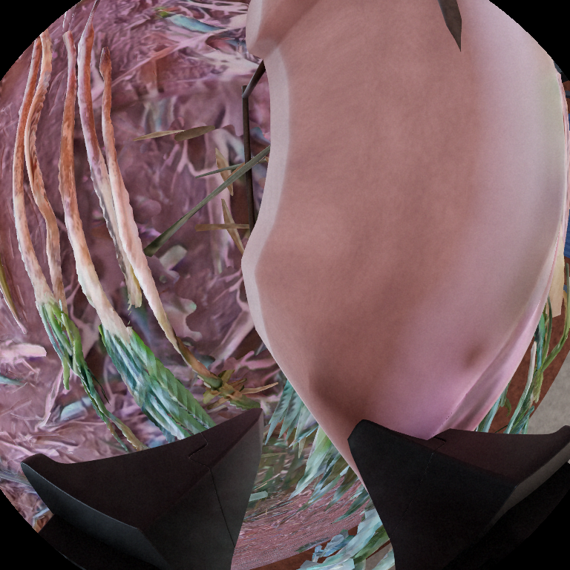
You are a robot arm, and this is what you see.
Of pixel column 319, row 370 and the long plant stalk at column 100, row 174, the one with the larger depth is the long plant stalk at column 100, row 174.
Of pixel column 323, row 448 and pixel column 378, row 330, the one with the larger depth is pixel column 323, row 448.
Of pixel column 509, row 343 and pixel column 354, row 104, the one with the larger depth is pixel column 354, row 104.
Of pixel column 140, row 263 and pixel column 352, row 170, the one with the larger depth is pixel column 140, row 263.
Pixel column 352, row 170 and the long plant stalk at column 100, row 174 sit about 242 mm from each other.
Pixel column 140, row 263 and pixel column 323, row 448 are 267 mm apart.
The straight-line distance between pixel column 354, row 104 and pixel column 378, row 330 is 82 mm.
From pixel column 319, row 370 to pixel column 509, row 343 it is 67 mm.
